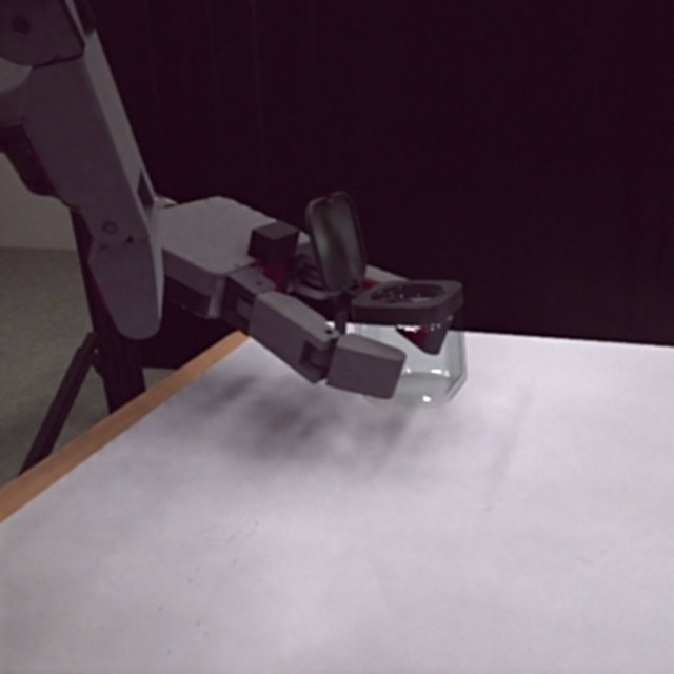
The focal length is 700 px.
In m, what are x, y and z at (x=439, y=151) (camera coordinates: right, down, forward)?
(0.282, -0.511, 1.921)

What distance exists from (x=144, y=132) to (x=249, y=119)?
38.6 centimetres

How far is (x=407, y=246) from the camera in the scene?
6.580 ft

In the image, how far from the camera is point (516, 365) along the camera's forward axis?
675 millimetres

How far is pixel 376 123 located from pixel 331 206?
58.86 inches

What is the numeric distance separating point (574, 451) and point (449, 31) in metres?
1.605

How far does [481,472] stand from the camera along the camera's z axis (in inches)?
19.69

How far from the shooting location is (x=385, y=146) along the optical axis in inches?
76.95

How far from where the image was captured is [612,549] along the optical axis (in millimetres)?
412

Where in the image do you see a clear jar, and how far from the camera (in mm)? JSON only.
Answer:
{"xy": [412, 315], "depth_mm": 495}

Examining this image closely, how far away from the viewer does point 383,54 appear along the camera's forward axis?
1.889 metres

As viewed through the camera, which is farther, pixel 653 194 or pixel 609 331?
pixel 609 331

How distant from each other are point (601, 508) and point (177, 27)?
2.078 m

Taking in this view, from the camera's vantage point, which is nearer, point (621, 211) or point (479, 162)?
point (621, 211)

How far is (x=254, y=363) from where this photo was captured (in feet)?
2.371

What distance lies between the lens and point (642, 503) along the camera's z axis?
17.80 inches

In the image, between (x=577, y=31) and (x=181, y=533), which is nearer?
(x=181, y=533)

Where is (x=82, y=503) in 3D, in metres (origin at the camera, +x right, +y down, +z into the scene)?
(-0.180, 0.118, 0.494)
